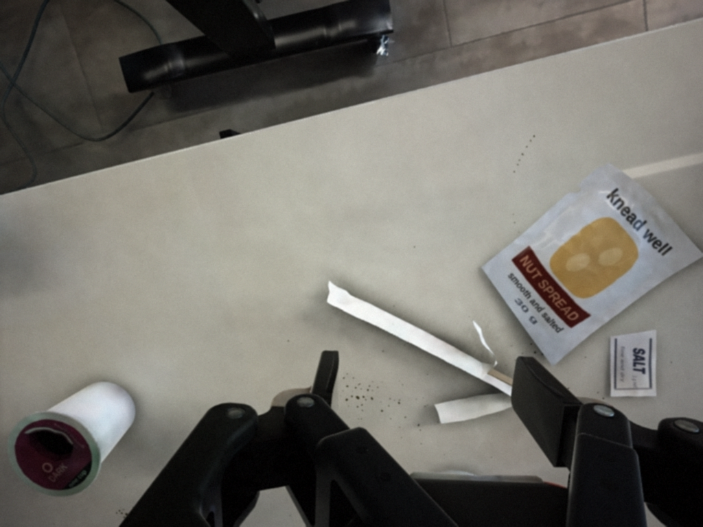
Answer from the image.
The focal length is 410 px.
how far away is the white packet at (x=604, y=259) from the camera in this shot It's about 21.8 centimetres away.
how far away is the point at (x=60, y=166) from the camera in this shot It's about 109.0 centimetres away.
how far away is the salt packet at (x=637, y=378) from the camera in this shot It's about 23.7 centimetres away.
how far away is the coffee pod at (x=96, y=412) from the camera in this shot It's about 22.5 centimetres away.
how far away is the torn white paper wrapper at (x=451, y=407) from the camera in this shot It's about 24.1 centimetres away.
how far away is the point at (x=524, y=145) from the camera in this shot It's about 21.7 centimetres away.
